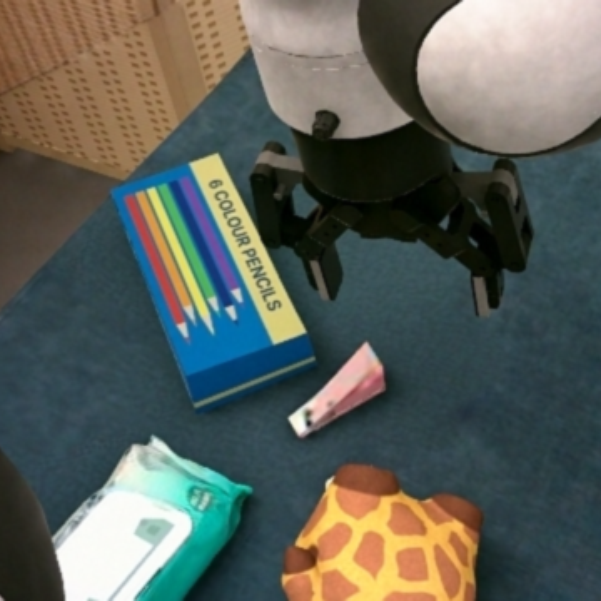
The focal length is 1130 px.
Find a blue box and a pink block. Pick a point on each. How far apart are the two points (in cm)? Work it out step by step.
Blue box: at (209, 264), depth ≈ 90.4 cm
Pink block: at (359, 386), depth ≈ 86.3 cm
Difference across the image ≈ 15.6 cm
Depth difference = 90.4 - 86.3 = 4.1 cm
Total distance = √(difference across the image² + depth difference²) = √(15.6² + 4.1²) = 16.1 cm
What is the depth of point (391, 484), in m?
0.72
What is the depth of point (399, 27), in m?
0.35
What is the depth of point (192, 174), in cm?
96.3
